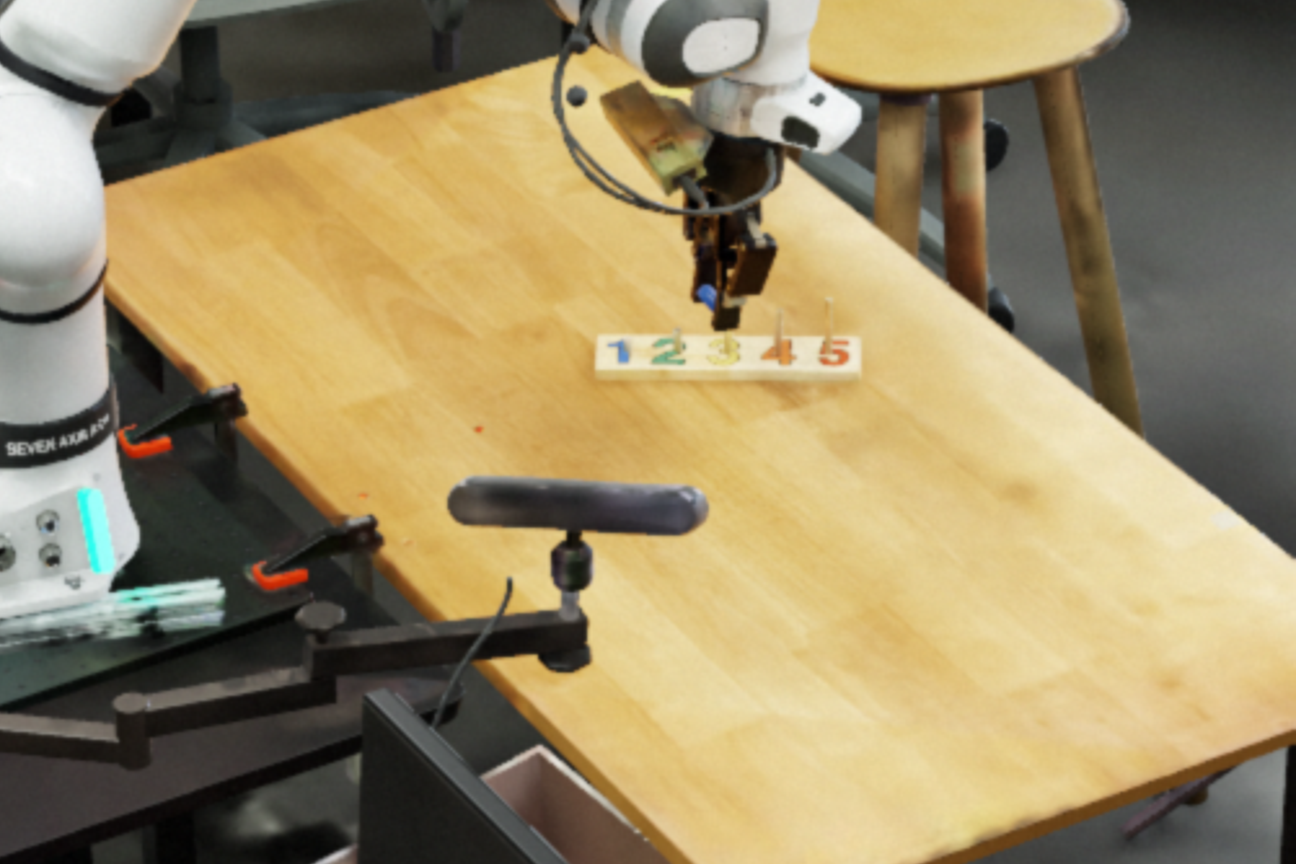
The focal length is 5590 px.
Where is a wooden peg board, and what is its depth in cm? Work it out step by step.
Pixel: (637, 355)
Edges: (597, 340), (860, 340)
Size in pixels = 860 − 597 = 263 px
Actual size ≈ 21.5 cm
Depth = focal length × actual size ÷ size in pixels = 5590 × 21.5 ÷ 263 = 457.0 cm
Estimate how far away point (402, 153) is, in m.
4.881
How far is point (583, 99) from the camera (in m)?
4.200
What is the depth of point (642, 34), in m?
4.255
